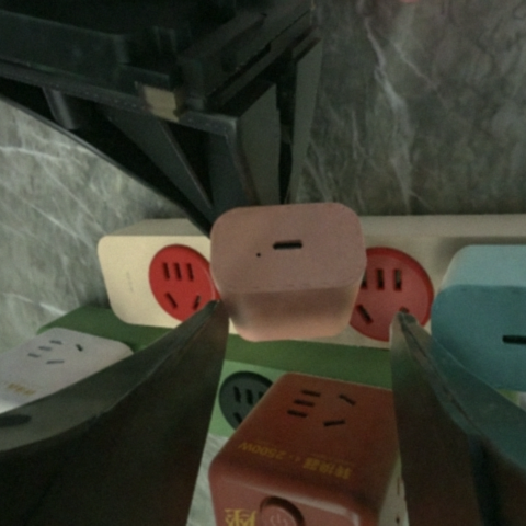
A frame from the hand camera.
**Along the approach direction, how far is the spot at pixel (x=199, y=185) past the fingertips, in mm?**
Along the gripper's pointing direction, the spot at pixel (x=199, y=185) lies ahead of the fingertips by 31 mm.

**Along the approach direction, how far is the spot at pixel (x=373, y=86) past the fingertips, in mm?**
Along the gripper's pointing direction, the spot at pixel (x=373, y=86) lies ahead of the fingertips by 88 mm.

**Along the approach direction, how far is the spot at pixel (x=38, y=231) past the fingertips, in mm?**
Along the gripper's pointing direction, the spot at pixel (x=38, y=231) lies ahead of the fingertips by 101 mm.

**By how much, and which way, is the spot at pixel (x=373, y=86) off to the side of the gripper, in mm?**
The side-to-side move that centers the gripper on the spot at pixel (x=373, y=86) is 22 mm to the right.

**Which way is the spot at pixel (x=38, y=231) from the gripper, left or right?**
The spot at pixel (x=38, y=231) is positioned to the gripper's left.

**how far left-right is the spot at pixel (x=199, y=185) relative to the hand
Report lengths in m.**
The off-center distance of the spot at pixel (x=199, y=185) from the gripper centerline is 0.034 m to the left.

